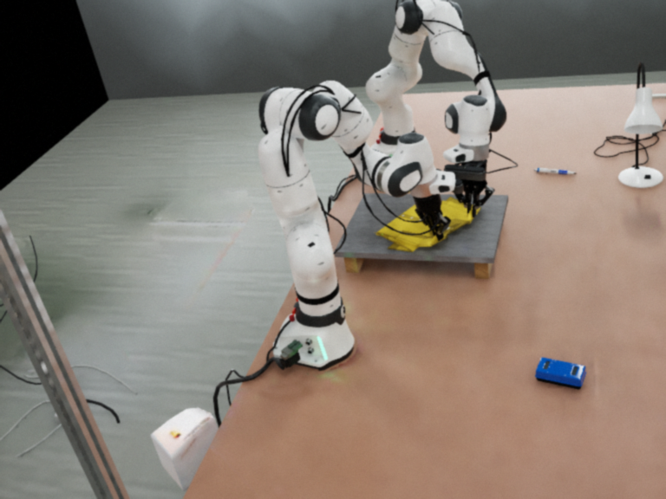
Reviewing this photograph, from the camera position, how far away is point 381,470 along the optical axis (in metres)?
1.74

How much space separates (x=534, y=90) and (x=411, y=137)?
1525mm

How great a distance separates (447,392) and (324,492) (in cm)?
40.5

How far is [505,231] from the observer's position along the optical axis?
2479mm

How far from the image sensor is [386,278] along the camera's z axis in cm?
236.4

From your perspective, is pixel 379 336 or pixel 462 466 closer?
pixel 462 466

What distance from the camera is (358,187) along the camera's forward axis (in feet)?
9.46

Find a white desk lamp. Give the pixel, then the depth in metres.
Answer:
(639, 116), 2.346 metres

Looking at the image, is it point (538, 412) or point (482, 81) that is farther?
point (482, 81)

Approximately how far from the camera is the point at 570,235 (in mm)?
2406

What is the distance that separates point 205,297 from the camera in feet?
12.31

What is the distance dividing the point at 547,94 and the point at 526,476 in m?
2.08

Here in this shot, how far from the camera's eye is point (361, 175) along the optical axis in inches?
83.71

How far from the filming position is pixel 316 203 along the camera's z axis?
6.144 feet

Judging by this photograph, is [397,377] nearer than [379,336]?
Yes

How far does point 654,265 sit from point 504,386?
65.6 centimetres

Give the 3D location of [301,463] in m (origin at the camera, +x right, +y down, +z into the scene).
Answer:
(-0.073, 0.496, 1.797)

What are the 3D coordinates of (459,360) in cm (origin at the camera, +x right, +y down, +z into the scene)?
(32.7, 28.9, 200.5)

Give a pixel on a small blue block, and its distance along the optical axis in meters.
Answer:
(571, 377), 1.839 meters
